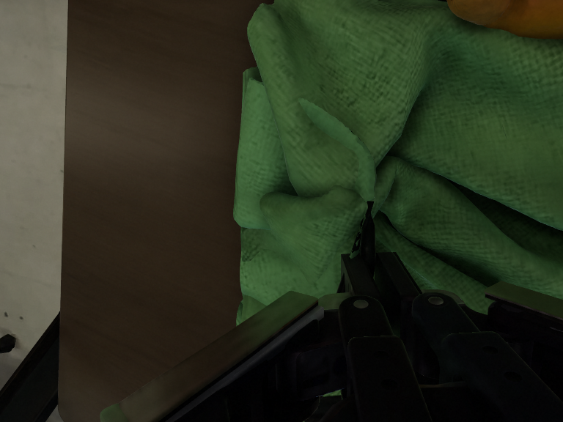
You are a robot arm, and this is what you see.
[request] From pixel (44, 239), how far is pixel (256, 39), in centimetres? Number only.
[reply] 141.7
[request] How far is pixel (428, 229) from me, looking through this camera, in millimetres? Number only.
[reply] 187
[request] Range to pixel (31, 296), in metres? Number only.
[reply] 1.512
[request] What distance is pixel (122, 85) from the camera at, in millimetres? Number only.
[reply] 244
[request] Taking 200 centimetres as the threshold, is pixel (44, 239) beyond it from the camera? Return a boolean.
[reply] False
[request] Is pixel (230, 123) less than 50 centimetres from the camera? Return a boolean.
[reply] True
